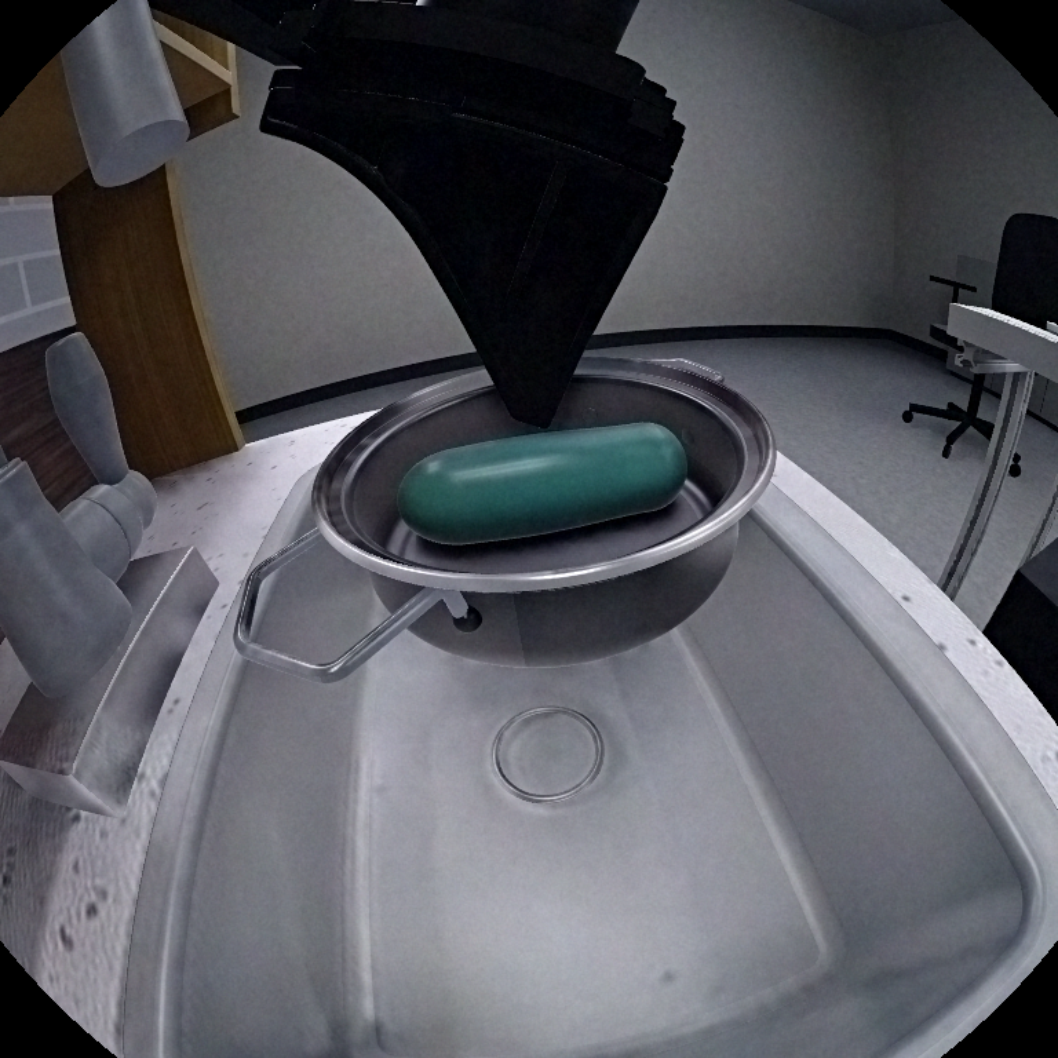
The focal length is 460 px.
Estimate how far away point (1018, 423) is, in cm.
21.3
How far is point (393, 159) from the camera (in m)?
0.080
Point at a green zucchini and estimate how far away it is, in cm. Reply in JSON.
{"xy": [522, 493], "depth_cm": 9.9}
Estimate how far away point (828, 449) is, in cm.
143.5
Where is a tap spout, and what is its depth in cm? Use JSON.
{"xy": [171, 150], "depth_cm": 4.4}
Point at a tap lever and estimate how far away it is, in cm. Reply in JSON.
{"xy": [81, 407], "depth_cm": 9.3}
